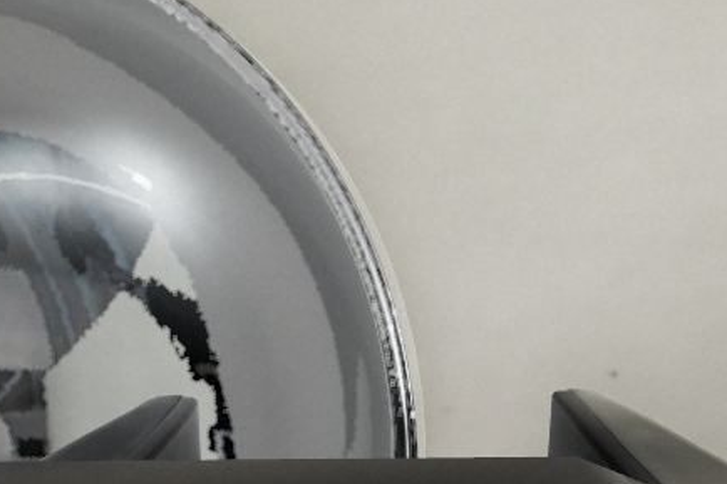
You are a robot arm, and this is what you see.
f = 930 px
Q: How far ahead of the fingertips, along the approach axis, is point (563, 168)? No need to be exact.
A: In the pointing direction, the distance still to close between the jaws and point (563, 168) is 6 cm.
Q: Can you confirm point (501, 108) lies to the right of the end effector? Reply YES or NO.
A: YES
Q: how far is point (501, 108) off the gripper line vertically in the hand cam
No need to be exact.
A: In the eye-in-hand camera, the up/down gap between the gripper's aim and point (501, 108) is 3 cm up.
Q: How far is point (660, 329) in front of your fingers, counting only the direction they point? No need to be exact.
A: The remaining forward travel before the fingers are even with point (660, 329) is 5 cm.
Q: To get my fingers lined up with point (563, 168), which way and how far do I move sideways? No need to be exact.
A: For the fingers to line up with point (563, 168), the hand should shift 3 cm to the right.
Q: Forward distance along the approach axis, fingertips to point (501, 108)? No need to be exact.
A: The along-axis distance from the fingertips to point (501, 108) works out to 7 cm.
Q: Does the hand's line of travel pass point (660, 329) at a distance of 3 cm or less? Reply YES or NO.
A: NO
